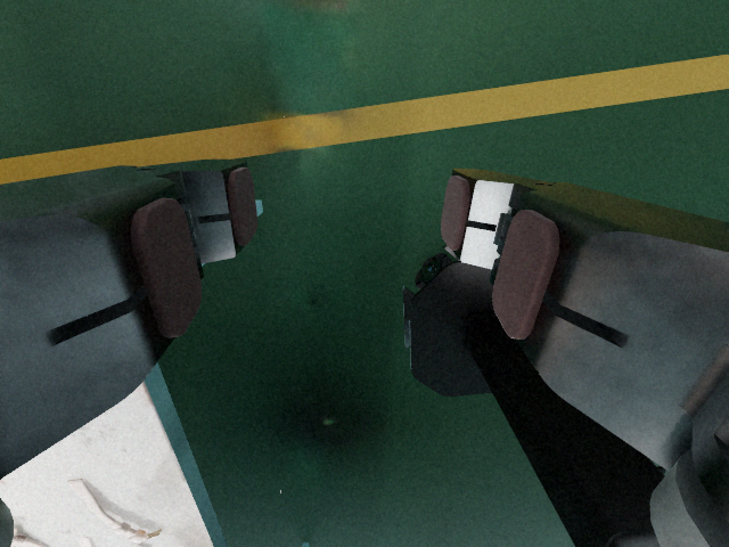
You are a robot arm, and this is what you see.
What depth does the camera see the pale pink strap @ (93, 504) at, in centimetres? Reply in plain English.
Around 38.8 centimetres.
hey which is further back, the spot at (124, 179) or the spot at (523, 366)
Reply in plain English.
The more distant is the spot at (523, 366).
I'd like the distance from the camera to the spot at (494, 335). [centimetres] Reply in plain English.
The depth is 79.0 centimetres.
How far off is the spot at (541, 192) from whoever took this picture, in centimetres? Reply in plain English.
The camera is 7.7 centimetres from the spot at (541, 192).
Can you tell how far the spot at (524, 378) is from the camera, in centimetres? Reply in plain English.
Somewhere near 65.1 centimetres.
